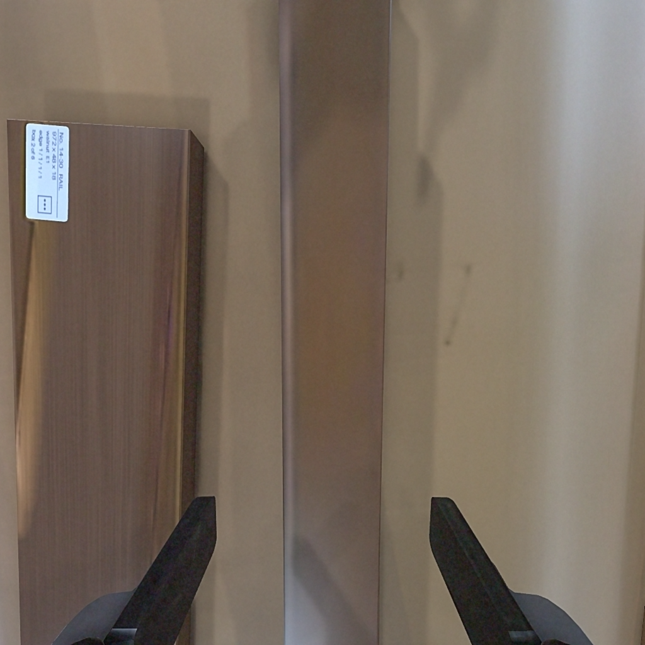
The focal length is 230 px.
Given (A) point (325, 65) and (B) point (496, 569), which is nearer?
(B) point (496, 569)

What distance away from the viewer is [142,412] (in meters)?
0.15

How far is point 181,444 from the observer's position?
0.16 m

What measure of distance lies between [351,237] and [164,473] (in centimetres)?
19.8

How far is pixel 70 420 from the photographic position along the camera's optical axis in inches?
6.12

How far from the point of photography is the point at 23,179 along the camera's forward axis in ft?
0.48

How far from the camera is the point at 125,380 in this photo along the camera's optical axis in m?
0.15

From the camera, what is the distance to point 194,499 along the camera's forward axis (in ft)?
0.27

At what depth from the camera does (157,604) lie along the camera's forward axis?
0.06 metres

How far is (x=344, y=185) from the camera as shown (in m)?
0.11

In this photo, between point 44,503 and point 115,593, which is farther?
point 44,503

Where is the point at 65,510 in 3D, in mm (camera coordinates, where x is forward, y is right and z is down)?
(160, -182, 133)

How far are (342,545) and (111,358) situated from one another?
0.18 meters

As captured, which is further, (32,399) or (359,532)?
(32,399)

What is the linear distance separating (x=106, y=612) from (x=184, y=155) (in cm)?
20.0

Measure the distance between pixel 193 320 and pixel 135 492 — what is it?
4.99 inches

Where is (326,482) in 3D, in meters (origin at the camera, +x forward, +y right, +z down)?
(0.117, 0.002, 0.083)
